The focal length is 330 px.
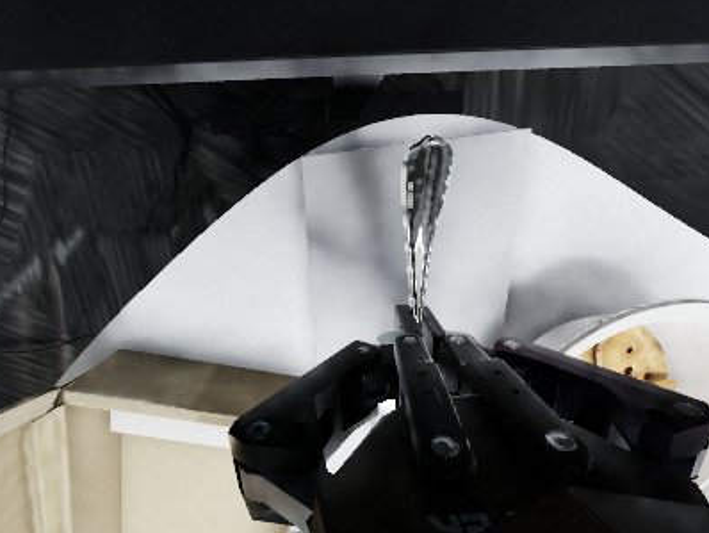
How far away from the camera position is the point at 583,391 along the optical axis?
0.098 metres

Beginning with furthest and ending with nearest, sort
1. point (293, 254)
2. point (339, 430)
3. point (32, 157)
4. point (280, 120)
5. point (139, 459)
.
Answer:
1. point (32, 157)
2. point (280, 120)
3. point (139, 459)
4. point (293, 254)
5. point (339, 430)

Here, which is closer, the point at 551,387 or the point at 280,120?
the point at 551,387

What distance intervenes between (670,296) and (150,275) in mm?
1079

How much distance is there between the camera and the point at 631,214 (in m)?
0.192

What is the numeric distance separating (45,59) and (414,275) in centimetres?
12.5

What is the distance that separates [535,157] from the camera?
182 mm

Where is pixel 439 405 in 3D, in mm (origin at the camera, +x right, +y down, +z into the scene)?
(21, 35, 80)

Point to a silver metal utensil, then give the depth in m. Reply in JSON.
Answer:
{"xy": [428, 157], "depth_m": 0.118}

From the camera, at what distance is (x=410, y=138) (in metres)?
0.177

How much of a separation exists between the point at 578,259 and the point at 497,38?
16.0cm

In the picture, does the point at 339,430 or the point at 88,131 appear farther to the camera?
the point at 88,131

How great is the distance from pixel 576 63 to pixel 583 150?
1.050 meters

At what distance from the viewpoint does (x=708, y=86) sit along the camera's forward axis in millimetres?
909

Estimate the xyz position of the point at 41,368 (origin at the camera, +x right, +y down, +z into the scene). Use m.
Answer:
(-0.950, 0.315, 1.001)

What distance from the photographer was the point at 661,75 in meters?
0.899

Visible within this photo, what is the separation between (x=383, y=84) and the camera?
871mm

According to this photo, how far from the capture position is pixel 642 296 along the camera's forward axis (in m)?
0.205
